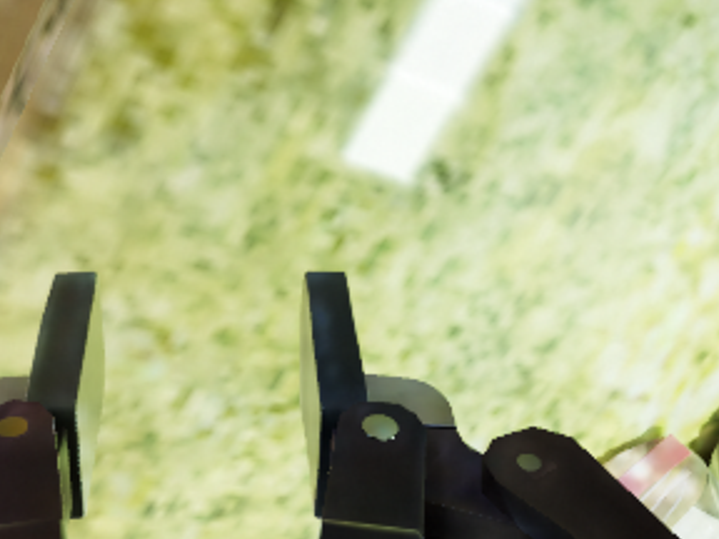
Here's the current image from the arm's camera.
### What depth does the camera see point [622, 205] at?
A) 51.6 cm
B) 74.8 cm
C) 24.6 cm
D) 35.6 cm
A

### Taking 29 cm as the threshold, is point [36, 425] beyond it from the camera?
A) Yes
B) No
B

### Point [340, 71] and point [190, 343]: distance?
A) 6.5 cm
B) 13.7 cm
B

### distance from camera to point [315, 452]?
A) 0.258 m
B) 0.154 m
B

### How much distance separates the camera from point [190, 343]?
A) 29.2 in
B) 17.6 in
B

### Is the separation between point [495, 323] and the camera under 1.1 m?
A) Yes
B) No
A

